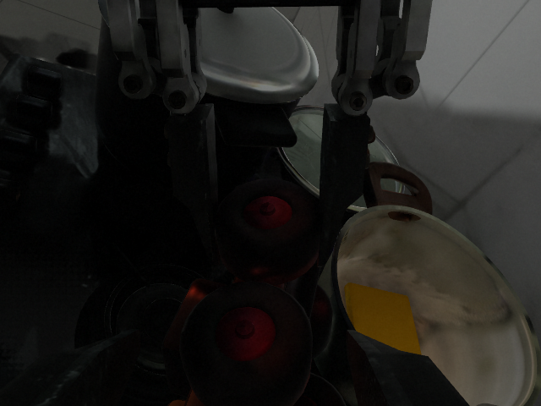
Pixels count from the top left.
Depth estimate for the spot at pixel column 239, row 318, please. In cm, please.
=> Looks like 13.3 centimetres.
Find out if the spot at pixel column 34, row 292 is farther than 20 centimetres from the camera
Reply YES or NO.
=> YES
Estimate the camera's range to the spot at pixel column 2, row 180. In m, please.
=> Roughly 0.418 metres.
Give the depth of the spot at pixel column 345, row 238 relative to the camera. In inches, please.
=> Its depth is about 16.2 inches.
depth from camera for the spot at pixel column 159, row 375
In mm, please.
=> Roughly 356 millimetres from the viewpoint.
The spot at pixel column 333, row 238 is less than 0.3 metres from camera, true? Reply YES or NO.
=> YES
